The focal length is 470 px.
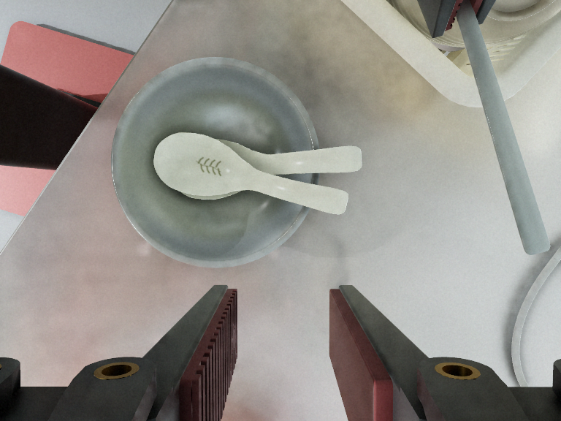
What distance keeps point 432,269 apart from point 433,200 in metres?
0.065

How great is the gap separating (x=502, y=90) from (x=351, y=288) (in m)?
0.257

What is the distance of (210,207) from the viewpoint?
1.423 ft

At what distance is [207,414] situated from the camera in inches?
3.36

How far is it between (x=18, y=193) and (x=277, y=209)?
100.9 cm

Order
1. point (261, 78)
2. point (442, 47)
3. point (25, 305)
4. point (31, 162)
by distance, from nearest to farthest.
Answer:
1. point (261, 78)
2. point (442, 47)
3. point (25, 305)
4. point (31, 162)

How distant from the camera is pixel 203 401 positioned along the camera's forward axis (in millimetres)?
80

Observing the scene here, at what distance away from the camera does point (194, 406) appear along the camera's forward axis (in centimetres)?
7.6

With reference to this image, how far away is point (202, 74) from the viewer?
15.21 inches

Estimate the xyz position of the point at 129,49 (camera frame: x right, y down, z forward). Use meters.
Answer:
(-0.389, -0.415, 1.199)

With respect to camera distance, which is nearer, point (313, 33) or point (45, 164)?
point (313, 33)

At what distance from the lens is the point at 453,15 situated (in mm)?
180

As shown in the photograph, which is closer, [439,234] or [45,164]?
[439,234]

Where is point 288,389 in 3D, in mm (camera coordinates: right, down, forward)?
(8, 171, 444)

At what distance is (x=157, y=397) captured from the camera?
0.067 meters

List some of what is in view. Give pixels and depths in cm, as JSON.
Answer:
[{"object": "long steel spoon", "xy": [529, 234], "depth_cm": 17.4}, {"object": "white power cord", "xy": [516, 327], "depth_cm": 42.9}, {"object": "cream spoon", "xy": [175, 168], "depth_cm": 41.8}]

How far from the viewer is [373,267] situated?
1.440ft

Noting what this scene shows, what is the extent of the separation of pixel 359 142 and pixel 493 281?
0.596ft
